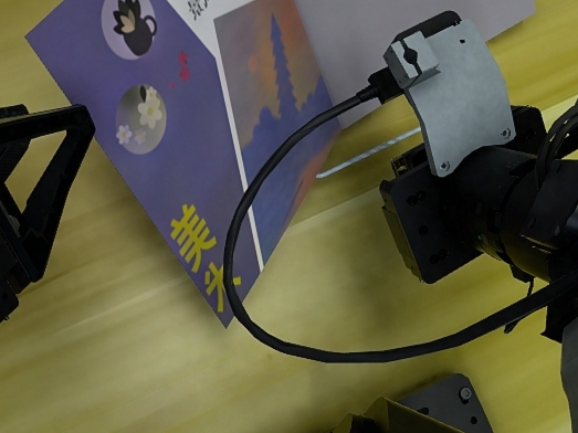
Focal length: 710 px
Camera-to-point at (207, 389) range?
50.9 cm

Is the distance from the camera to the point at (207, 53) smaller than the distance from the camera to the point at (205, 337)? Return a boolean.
True

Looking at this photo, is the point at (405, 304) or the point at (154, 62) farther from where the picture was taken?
The point at (405, 304)

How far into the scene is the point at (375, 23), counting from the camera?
51.1 cm

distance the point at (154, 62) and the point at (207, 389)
24.9 cm

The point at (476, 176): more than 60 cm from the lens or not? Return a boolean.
False

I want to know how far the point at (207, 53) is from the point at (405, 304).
25.0 cm

